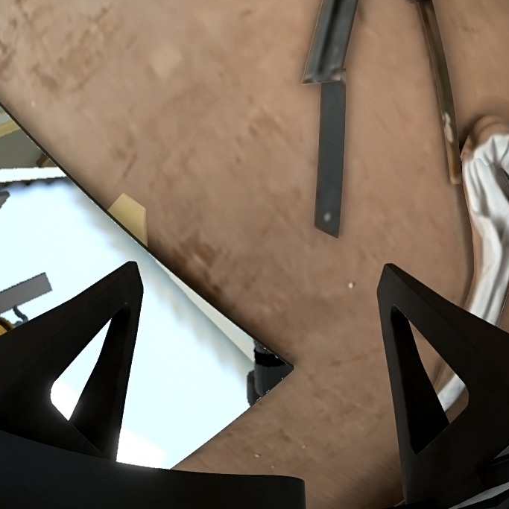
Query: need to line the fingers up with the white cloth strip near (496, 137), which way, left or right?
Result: right
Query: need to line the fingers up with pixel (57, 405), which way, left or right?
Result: left
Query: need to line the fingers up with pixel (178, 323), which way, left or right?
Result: left
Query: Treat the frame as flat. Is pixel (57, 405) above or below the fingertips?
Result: below
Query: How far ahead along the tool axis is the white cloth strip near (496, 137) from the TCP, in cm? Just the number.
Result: 10.0
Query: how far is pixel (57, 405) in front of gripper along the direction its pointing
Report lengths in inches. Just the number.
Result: 0.8
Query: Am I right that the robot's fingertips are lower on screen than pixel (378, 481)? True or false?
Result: false
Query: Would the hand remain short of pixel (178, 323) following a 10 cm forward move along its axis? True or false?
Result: false
